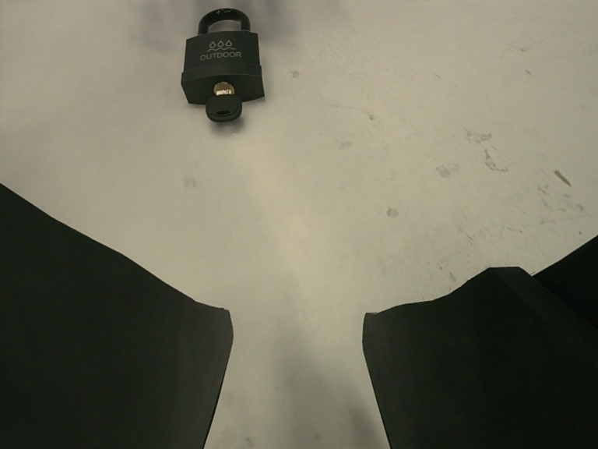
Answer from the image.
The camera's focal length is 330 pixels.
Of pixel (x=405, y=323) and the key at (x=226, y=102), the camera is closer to pixel (x=405, y=323).
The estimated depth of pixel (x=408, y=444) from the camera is 68 mm.
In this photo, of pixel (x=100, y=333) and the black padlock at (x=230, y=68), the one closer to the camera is pixel (x=100, y=333).
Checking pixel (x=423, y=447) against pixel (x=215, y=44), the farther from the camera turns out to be pixel (x=215, y=44).
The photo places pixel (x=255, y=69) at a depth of 230 mm.
